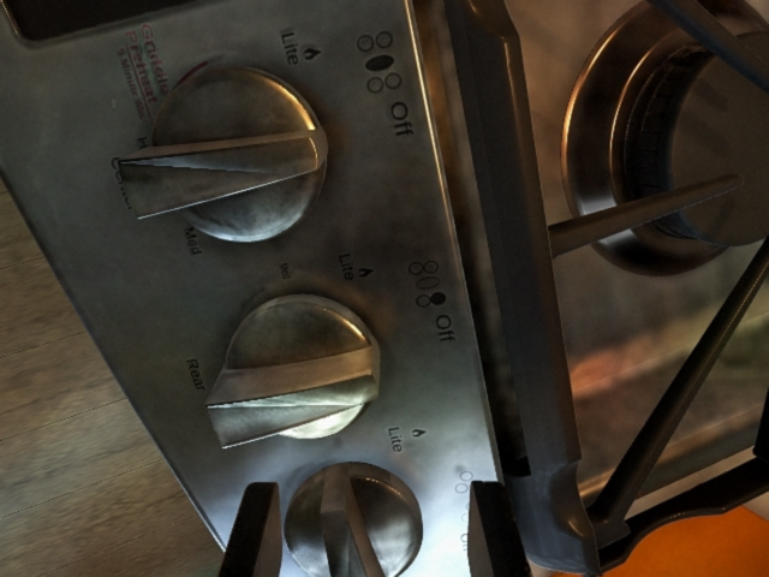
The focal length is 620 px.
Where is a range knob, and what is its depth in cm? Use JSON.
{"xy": [268, 372], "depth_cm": 19.6}
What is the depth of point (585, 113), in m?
0.276
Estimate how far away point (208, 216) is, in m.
0.185
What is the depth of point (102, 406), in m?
1.109
